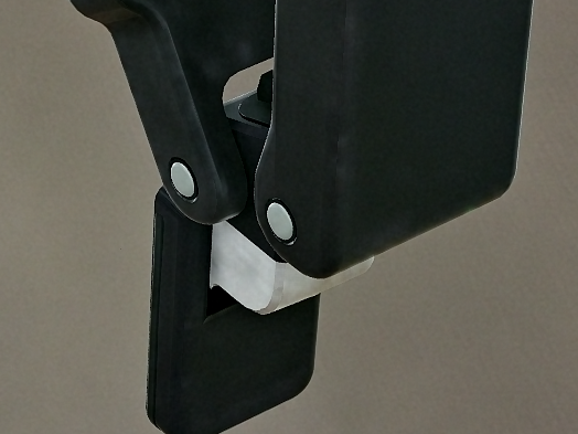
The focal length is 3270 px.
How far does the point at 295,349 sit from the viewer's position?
396 mm

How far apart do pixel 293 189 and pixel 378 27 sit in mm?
24

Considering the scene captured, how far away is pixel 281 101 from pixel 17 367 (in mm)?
343

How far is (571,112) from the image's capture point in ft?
2.452

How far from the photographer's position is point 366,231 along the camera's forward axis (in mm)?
346

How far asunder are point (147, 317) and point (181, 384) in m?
0.303

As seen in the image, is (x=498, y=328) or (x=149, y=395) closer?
(x=149, y=395)

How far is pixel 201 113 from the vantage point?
1.176 ft

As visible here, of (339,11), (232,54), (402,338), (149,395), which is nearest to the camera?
(339,11)

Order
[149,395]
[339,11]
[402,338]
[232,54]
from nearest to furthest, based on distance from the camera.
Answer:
[339,11] → [232,54] → [149,395] → [402,338]

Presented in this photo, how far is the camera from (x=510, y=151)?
35.5 cm

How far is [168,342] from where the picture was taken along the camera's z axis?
0.384 metres

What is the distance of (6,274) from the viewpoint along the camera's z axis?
0.697 m

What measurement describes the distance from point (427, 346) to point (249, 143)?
0.331m

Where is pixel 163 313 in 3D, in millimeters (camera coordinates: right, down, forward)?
(-15, 11, 382)

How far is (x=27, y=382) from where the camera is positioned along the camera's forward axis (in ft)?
2.208

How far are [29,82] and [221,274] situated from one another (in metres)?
0.377

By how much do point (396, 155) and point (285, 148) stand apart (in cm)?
1.2

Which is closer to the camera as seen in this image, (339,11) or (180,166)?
(339,11)

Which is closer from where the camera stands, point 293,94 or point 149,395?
point 293,94

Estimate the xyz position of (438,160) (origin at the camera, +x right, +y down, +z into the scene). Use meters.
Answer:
(0.016, -0.006, 0.347)

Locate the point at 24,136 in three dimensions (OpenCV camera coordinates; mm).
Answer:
(-59, -18, 732)

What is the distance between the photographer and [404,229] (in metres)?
0.350
